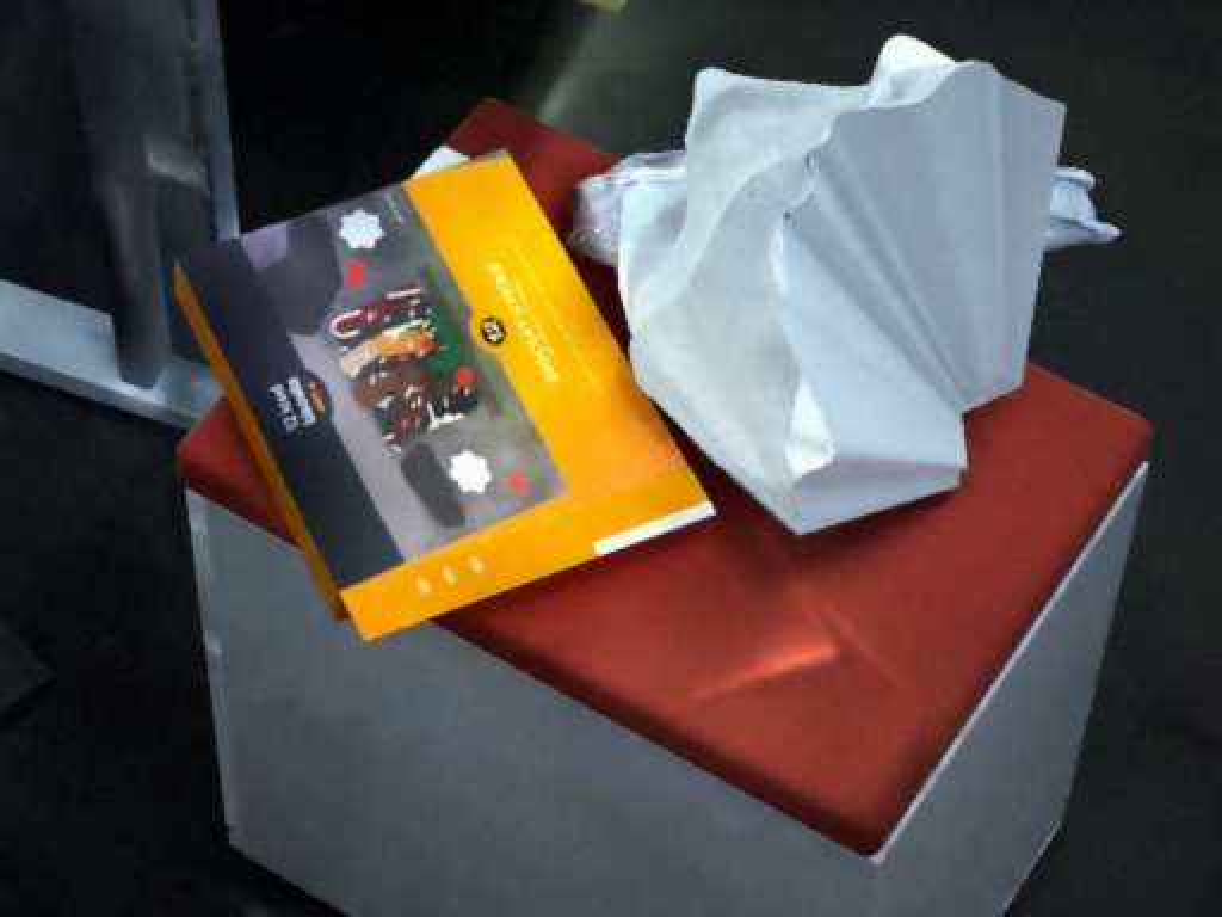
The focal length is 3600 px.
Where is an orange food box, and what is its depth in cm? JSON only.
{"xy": [437, 357], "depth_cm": 246.7}
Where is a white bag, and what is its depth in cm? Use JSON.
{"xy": [853, 385], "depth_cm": 232.6}
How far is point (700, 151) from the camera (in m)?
2.388
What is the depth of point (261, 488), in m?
2.450
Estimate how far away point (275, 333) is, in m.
2.476
